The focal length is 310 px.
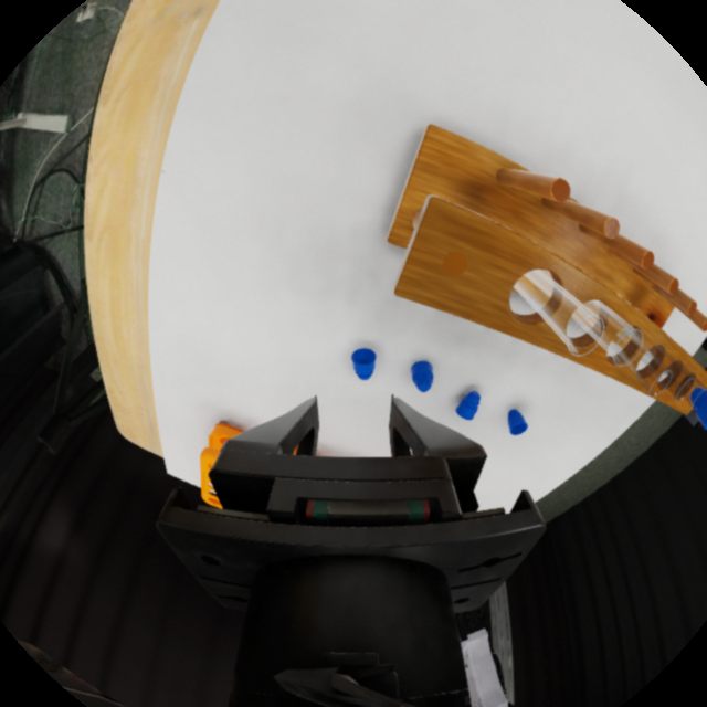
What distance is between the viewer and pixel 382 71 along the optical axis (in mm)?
108

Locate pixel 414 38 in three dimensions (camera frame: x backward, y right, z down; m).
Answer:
(-0.093, 0.031, -0.161)

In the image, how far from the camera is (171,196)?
0.498ft

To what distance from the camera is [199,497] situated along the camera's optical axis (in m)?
1.094

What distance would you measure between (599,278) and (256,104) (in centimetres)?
23.0

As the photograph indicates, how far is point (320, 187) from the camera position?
0.149 meters

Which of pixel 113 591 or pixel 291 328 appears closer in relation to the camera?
pixel 291 328

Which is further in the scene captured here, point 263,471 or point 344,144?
point 344,144

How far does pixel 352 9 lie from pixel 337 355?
8.74 inches

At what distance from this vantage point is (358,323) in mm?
199

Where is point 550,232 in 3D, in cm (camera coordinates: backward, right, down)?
(-13.8, 11.1, -6.8)

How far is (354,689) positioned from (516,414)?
0.799ft

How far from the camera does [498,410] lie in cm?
23.8

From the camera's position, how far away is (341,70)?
0.356ft

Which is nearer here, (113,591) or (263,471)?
(263,471)

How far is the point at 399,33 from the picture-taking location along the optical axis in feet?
0.304

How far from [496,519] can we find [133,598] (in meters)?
1.300
